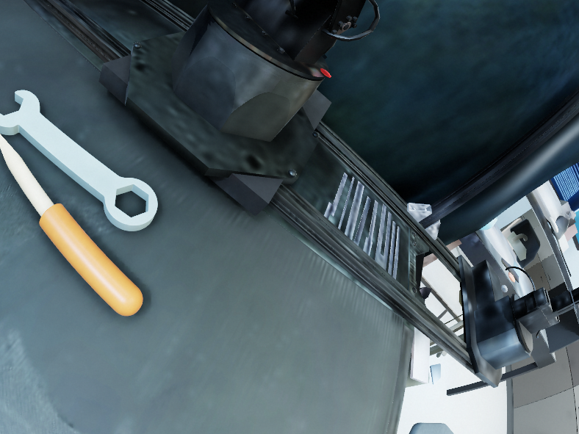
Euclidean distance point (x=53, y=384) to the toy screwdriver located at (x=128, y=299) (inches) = 3
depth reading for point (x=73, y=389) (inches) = 4
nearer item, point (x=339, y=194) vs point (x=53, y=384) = point (x=53, y=384)
